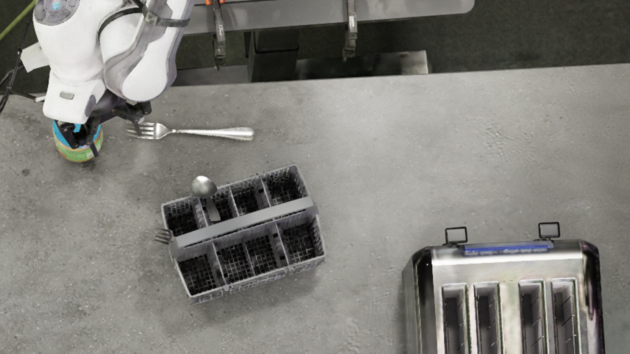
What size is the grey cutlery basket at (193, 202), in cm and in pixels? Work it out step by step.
Physical span ≈ 23.0 cm
Edges: (170, 256), (317, 210)
Apparent span = √((317 - 170)² + (256 - 210)²) = 154 px
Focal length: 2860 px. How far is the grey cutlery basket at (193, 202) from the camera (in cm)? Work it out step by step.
Distance from the camera = focal length · physical span / apparent span = 2860 · 23.0 / 154 = 427.1 cm
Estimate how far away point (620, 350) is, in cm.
438.4
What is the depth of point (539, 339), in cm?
423.1
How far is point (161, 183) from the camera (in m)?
4.415
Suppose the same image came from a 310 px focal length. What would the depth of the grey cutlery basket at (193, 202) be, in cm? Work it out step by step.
Distance from the camera = focal length · physical span / apparent span = 310 · 23.0 / 154 = 46.3 cm
